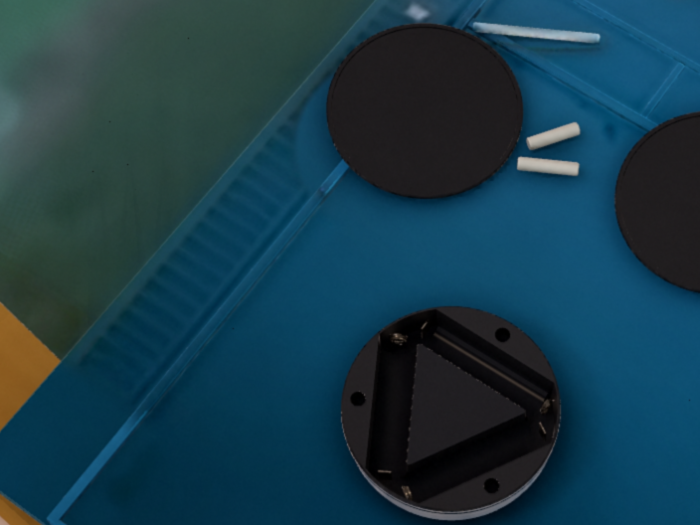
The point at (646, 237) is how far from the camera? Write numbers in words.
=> sixty-one centimetres
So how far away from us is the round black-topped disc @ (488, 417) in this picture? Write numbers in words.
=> fifty-seven centimetres
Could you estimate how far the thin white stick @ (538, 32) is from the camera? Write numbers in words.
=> sixty-five centimetres
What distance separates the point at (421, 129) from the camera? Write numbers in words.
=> sixty-three centimetres
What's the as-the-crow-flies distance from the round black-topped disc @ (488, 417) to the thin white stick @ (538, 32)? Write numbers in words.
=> fifteen centimetres
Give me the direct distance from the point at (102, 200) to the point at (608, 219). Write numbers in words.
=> seventeen centimetres
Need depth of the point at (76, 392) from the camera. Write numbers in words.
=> sixty-one centimetres
